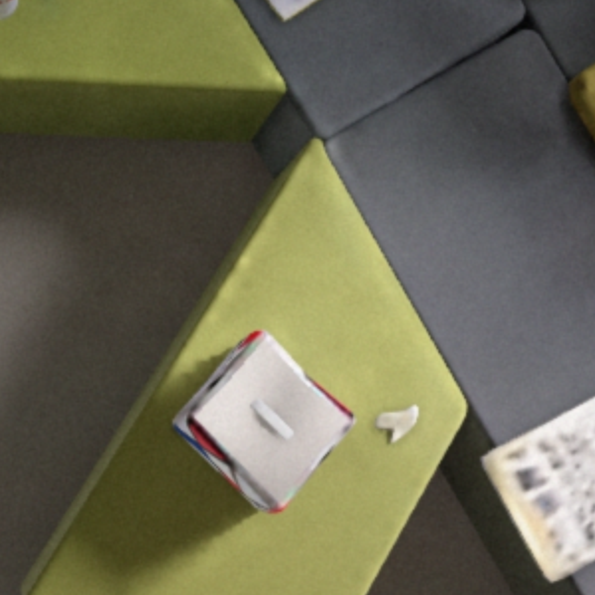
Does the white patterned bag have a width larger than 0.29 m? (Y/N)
N

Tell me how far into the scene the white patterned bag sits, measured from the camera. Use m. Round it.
2.4

